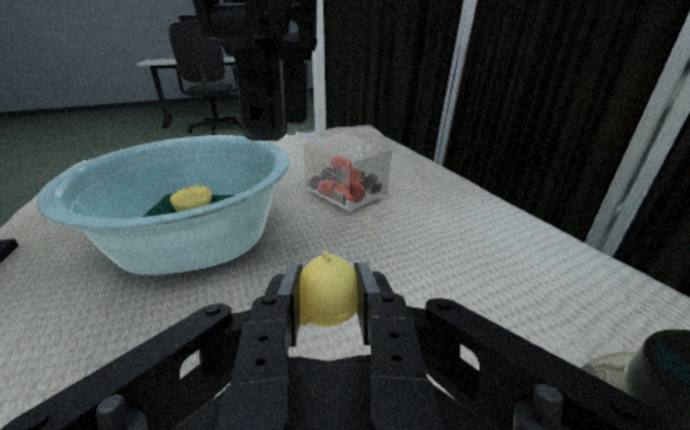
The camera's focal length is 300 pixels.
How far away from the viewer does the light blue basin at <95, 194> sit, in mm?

The camera is 344 mm from the light blue basin at <95, 194>.

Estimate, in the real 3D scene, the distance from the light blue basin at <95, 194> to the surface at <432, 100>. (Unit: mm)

About 852 mm, straight-line.

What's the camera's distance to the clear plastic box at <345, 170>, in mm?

I'd say 405 mm.

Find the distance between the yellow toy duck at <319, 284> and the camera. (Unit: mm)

Maybe 134 mm.

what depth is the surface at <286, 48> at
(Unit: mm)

Roughly 179 mm from the viewpoint.

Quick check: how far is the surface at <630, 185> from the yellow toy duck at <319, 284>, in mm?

The distance is about 654 mm.

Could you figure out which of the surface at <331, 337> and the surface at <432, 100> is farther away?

The surface at <432, 100> is further.

